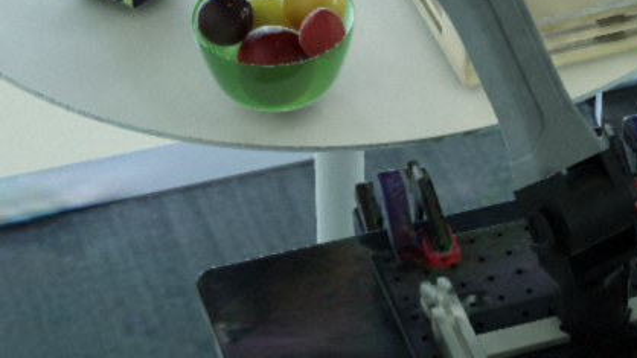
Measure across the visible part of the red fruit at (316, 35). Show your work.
Actual size ≈ 4.3 cm
Endpoints: (303, 49), (337, 15)
Apparent size = √((337 − 303)² + (49 − 15)²) = 48 px
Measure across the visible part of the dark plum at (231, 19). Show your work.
Actual size ≈ 5.2 cm
Endpoints: (196, 19), (254, 19)
Apparent size = 254 − 196 = 58 px
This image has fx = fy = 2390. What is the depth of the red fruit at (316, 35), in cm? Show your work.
Depth = focal length × actual size ÷ apparent size = 2390 × 4.3 ÷ 48 = 214.1 cm
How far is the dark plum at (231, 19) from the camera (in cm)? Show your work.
Depth = focal length × actual size ÷ apparent size = 2390 × 5.2 ÷ 58 = 214.3 cm
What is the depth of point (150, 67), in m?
2.26
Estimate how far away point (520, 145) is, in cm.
192.5
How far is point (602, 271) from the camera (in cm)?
193.5
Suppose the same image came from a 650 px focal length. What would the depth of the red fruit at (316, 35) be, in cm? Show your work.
Depth = focal length × actual size ÷ apparent size = 650 × 4.3 ÷ 48 = 58.2 cm
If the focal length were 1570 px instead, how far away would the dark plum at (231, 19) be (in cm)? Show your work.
Depth = focal length × actual size ÷ apparent size = 1570 × 5.2 ÷ 58 = 140.8 cm
